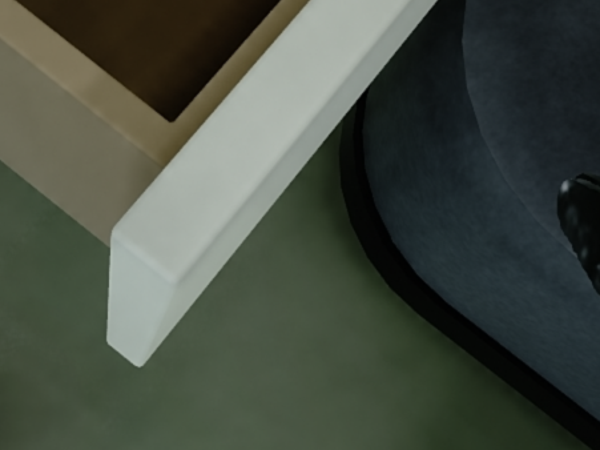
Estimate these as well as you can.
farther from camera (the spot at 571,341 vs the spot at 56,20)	The spot at 571,341
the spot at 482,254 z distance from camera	54 cm
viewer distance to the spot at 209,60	33 cm
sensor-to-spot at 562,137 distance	50 cm
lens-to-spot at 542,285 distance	53 cm
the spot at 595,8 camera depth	52 cm
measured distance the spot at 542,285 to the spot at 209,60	29 cm
